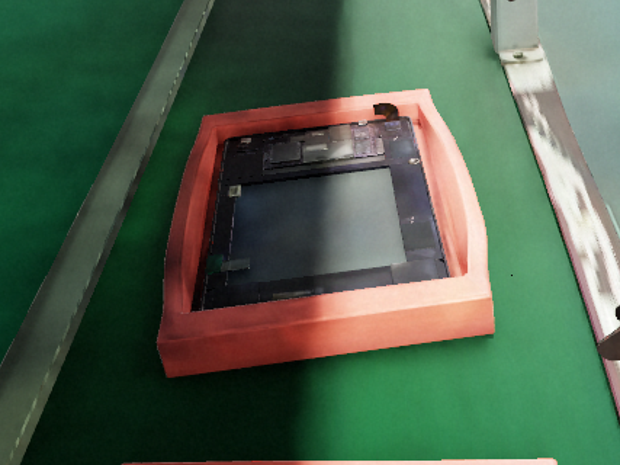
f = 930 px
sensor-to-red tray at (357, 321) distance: 58.4 cm
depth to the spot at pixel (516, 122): 83.7 cm
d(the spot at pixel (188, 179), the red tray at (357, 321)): 24.3 cm
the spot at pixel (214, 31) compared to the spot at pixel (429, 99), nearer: The spot at pixel (429, 99)
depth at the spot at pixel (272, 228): 70.8 cm
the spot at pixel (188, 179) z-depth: 76.5 cm
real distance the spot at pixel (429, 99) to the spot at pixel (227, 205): 21.8 cm
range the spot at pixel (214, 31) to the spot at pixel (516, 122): 45.9 cm
